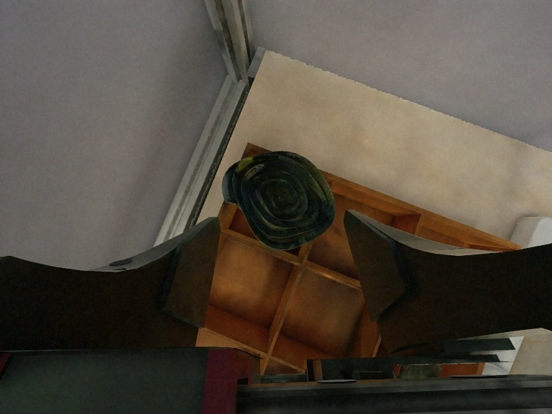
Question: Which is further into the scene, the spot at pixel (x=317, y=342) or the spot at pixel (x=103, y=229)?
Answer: spot at pixel (x=317, y=342)

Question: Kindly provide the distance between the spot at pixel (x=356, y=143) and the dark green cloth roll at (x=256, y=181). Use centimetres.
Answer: 14.4

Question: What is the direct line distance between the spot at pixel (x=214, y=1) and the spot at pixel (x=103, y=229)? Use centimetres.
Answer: 23.0

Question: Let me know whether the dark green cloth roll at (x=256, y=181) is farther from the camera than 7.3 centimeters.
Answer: Yes

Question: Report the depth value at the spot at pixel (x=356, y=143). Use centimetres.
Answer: 25.4

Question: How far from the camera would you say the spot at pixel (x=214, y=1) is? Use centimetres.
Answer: 19.7

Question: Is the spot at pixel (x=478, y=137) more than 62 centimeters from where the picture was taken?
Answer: No

